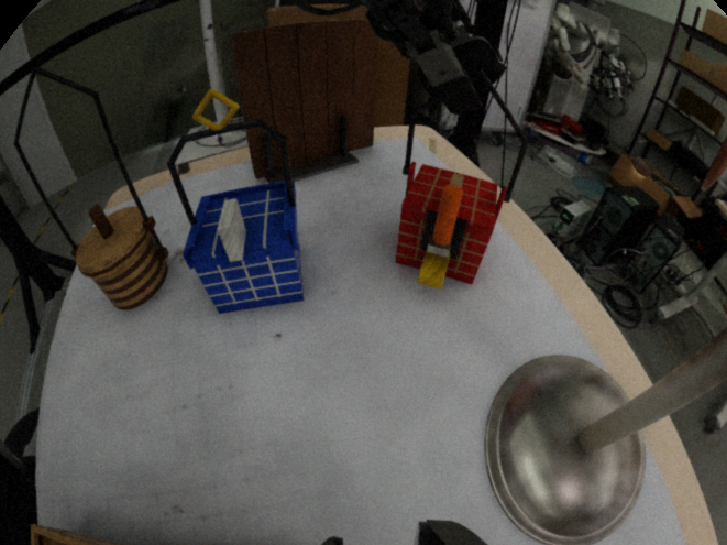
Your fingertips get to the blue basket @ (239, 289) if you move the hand 0.103 m left, 0.072 m up and 0.145 m forward.
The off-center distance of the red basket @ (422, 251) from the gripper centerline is 0.037 m right.
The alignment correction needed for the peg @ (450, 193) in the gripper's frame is 0.045 m right and 0.134 m up.
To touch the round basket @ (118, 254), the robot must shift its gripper 0.206 m left, 0.106 m up and 0.122 m forward.
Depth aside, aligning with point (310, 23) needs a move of 0.070 m left and 0.353 m up.
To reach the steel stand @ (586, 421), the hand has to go right.
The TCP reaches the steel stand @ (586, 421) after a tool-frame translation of 0.146 m right, 0.012 m down and 0.089 m forward.
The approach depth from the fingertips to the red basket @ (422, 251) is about 0.186 m.
